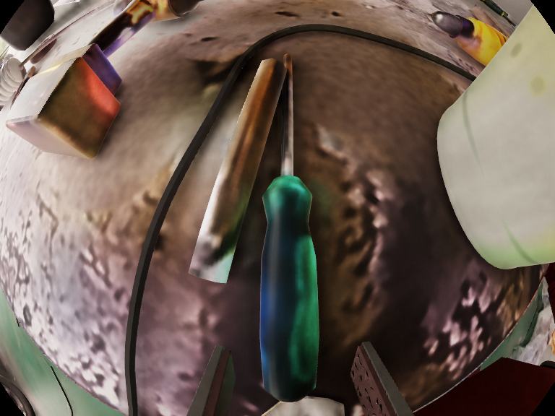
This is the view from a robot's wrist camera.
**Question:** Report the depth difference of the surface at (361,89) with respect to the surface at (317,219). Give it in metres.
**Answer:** 0.026

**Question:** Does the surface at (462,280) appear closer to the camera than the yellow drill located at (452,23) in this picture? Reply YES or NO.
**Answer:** YES

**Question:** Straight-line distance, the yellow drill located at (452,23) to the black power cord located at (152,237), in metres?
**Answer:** 0.381

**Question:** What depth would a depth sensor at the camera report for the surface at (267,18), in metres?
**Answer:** 0.184

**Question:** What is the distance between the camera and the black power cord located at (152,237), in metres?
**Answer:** 0.116

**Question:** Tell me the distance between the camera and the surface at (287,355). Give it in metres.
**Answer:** 0.083

